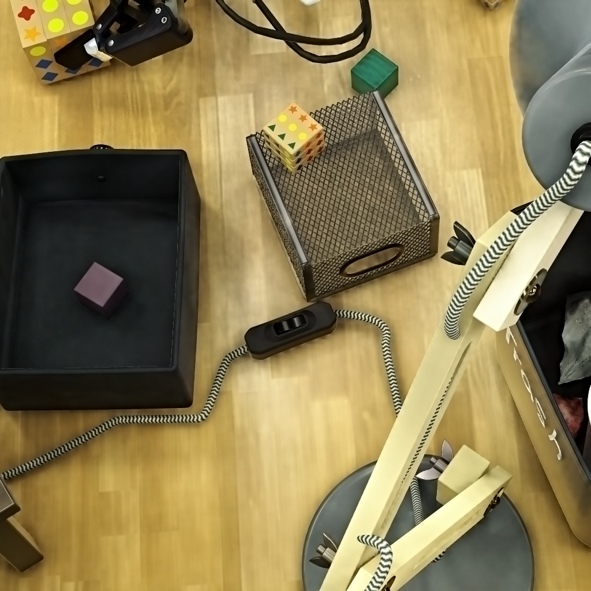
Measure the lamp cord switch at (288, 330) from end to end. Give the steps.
True span ≈ 6.4 cm
Endpoints: (247, 347), (334, 313)
Span in the image = √((334 − 247)² + (347 − 313)²) = 93 px
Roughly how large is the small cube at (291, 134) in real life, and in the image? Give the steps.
True span ≈ 4.0 cm
Endpoints: (275, 116), (312, 158)
Span in the image = √((312 − 275)² + (158 − 116)²) = 56 px
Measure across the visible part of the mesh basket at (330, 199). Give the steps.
True span ≈ 12.4 cm
Endpoints: (313, 112), (376, 278)
Span in the image = √((376 − 313)² + (278 − 112)²) = 178 px
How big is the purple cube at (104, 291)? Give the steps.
True span ≈ 3.4 cm
Endpoints: (83, 276), (120, 304)
Span in the image = √((120 − 83)² + (304 − 276)²) = 46 px
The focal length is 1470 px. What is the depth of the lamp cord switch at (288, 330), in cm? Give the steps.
Distance = focal length × true span / span in the image = 1470 × 6.4 / 93 = 101.2 cm
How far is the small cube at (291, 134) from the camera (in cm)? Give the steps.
Distance = focal length × true span / span in the image = 1470 × 4.0 / 56 = 105.0 cm
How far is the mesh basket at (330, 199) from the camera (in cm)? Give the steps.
Distance = focal length × true span / span in the image = 1470 × 12.4 / 178 = 102.4 cm
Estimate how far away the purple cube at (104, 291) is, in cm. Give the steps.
Distance = focal length × true span / span in the image = 1470 × 3.4 / 46 = 108.7 cm
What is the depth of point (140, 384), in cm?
96.0
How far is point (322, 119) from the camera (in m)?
1.019
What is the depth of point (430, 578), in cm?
94.0
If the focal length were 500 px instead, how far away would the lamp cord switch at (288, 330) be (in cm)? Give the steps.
Distance = focal length × true span / span in the image = 500 × 6.4 / 93 = 34.4 cm
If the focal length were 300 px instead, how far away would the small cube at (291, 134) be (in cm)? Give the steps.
Distance = focal length × true span / span in the image = 300 × 4.0 / 56 = 21.4 cm
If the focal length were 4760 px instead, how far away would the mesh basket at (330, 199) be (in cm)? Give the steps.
Distance = focal length × true span / span in the image = 4760 × 12.4 / 178 = 331.6 cm
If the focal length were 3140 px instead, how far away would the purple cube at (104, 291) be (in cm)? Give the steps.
Distance = focal length × true span / span in the image = 3140 × 3.4 / 46 = 232.1 cm
